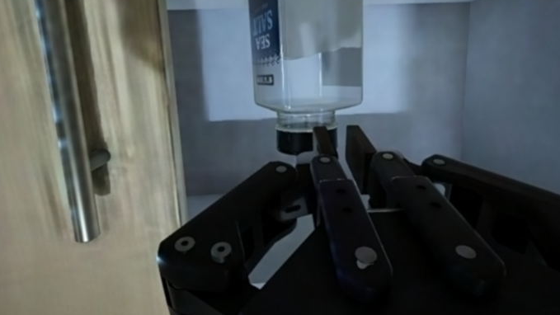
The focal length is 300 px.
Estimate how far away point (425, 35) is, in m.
0.479
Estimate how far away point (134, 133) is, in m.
0.186
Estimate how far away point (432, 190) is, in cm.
9.1
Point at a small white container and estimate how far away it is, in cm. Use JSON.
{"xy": [310, 4], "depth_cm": 21.2}
